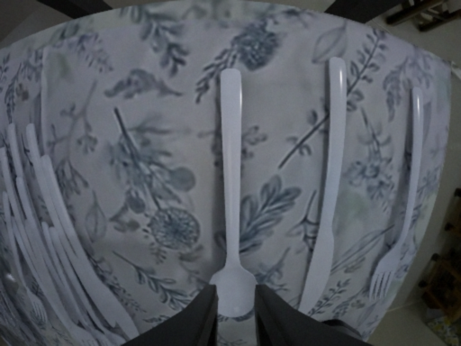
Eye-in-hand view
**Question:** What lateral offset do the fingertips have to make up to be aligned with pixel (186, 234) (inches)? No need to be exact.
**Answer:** left: 1 inch

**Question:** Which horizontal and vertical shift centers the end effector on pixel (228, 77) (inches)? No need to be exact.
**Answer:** left: 0 inches, up: 4 inches

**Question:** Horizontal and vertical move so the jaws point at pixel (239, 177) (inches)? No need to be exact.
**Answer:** right: 0 inches, up: 2 inches

